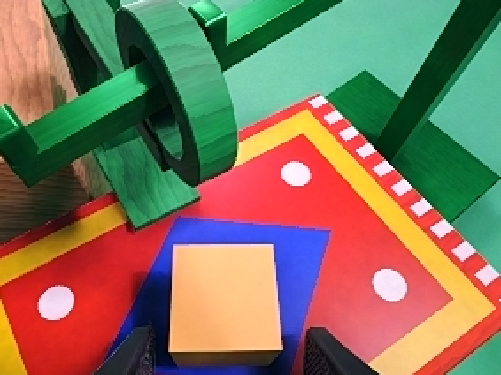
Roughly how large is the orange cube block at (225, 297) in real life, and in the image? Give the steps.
Real size ≈ 3.7 cm
Opposite edges: (225, 244), (225, 366)
Size in the image = 366 - 244 = 122 px
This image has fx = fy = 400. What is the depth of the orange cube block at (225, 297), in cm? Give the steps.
Depth = focal length * real size / size in the image = 400 * 3.7 / 122 = 12.1 cm
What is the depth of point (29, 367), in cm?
12.8
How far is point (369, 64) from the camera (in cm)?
30.5
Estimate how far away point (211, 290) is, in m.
0.11
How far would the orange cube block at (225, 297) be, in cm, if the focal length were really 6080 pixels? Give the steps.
Depth = focal length * real size / size in the image = 6080 * 3.7 / 122 = 184.4 cm
